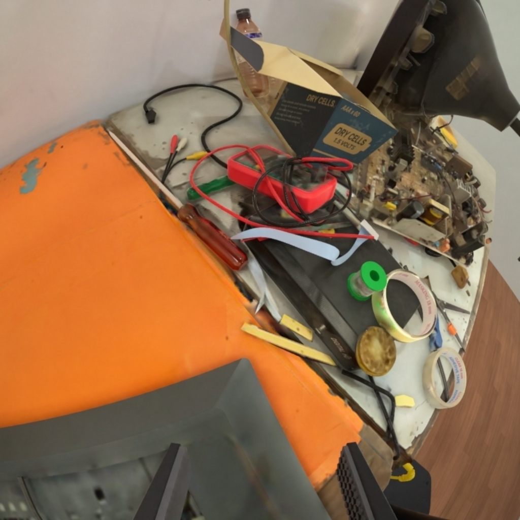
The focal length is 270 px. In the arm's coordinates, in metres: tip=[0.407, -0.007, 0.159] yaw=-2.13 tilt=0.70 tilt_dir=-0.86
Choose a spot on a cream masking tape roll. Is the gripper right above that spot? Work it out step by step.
Cream masking tape roll: pixel (392, 329)
Where the gripper would land: (233, 430)
Offset right in the picture ≈ 0.164 m
Offset up in the picture ≈ 0.090 m
Picture right, in the arm's axes = (cos(yaw), sin(yaw)) = (cos(-2.13), sin(-2.13)) = (-0.531, -0.848)
Picture up, in the arm's axes = (-sin(yaw), cos(yaw)) = (0.848, -0.531)
Move = offset right × picture right + offset up × picture up = 0.164 × (-0.531, -0.848) + 0.090 × (0.848, -0.531) = (-0.011, -0.187) m
New position = tip + move = (0.407, -0.007) + (-0.011, -0.187) = (0.396, -0.194) m
Distance to move = √((-0.011)² + (-0.187)²) = 0.187 m
Lined up (within 0.02 m)? 0.187 ≥ 0.02, so no
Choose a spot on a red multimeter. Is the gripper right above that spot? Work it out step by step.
Red multimeter: pixel (307, 196)
Where the gripper would land: (233, 430)
Offset right in the picture ≈ 0.068 m
Offset up in the picture ≈ 0.228 m
Picture right, in the arm's axes = (cos(yaw), sin(yaw)) = (cos(-2.13), sin(-2.13)) = (-0.531, -0.848)
Picture up, in the arm's axes = (-sin(yaw), cos(yaw)) = (0.848, -0.531)
Move = offset right × picture right + offset up × picture up = 0.068 × (-0.531, -0.848) + 0.228 × (0.848, -0.531) = (0.157, -0.179) m
New position = tip + move = (0.407, -0.007) + (0.157, -0.179) = (0.564, -0.186) m
Distance to move = √(0.157² + (-0.179)²) = 0.238 m
Lined up (within 0.02 m)? 0.238 ≥ 0.02, so no
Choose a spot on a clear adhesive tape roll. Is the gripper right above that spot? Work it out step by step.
Clear adhesive tape roll: pixel (458, 383)
Where the gripper would land: (233, 430)
Offset right in the picture ≈ 0.329 m
Offset up in the picture ≈ 0.015 m
Picture right, in the arm's axes = (cos(yaw), sin(yaw)) = (cos(-2.13), sin(-2.13)) = (-0.531, -0.848)
Picture up, in the arm's axes = (-sin(yaw), cos(yaw)) = (0.848, -0.531)
Move = offset right × picture right + offset up × picture up = 0.329 × (-0.531, -0.848) + 0.015 × (0.848, -0.531) = (-0.162, -0.287) m
New position = tip + move = (0.407, -0.007) + (-0.162, -0.287) = (0.245, -0.294) m
Distance to move = √((-0.162)² + (-0.287)²) = 0.330 m
Lined up (within 0.02 m)? 0.330 ≥ 0.02, so no
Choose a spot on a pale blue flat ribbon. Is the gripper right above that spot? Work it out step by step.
Pale blue flat ribbon: pixel (328, 252)
Where the gripper would land: (233, 430)
Offset right in the picture ≈ 0.068 m
Offset up in the picture ≈ 0.144 m
Picture right, in the arm's axes = (cos(yaw), sin(yaw)) = (cos(-2.13), sin(-2.13)) = (-0.531, -0.848)
Picture up, in the arm's axes = (-sin(yaw), cos(yaw)) = (0.848, -0.531)
Move = offset right × picture right + offset up × picture up = 0.068 × (-0.531, -0.848) + 0.144 × (0.848, -0.531) = (0.086, -0.134) m
New position = tip + move = (0.407, -0.007) + (0.086, -0.134) = (0.493, -0.141) m
Distance to move = √(0.086² + (-0.134)²) = 0.159 m
Lined up (within 0.02 m)? 0.159 ≥ 0.02, so no
